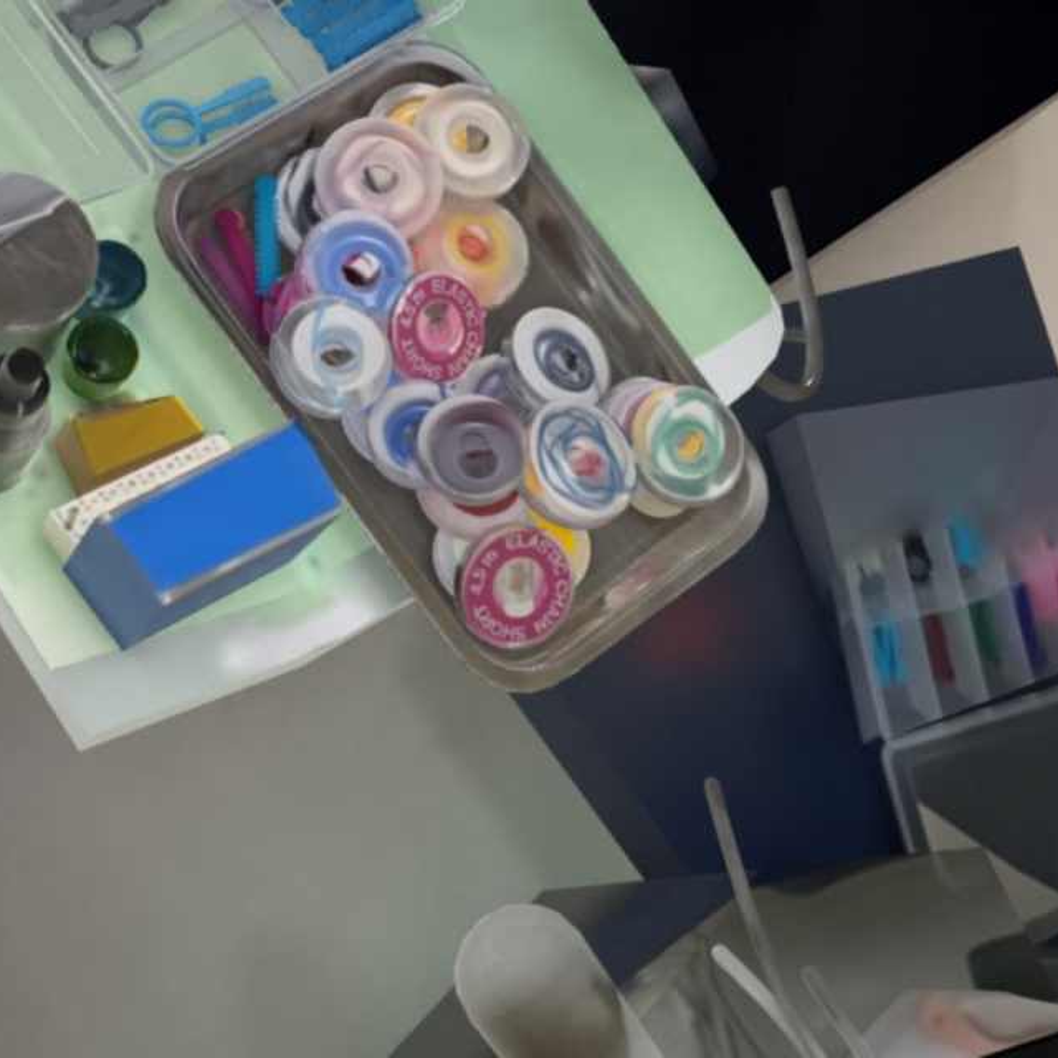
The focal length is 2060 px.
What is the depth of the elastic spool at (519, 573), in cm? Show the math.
Physical span ≈ 5.6 cm
Edge pixels: (486, 641), (542, 529)
Span in pixels = √((542 - 486)² + (641 - 529)²) = 125 px
Depth = focal length × physical span / span in pixels = 2060 × 5.6 / 125 = 92.3 cm
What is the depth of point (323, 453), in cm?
90.9
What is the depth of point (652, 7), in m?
1.809
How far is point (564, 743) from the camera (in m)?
1.555
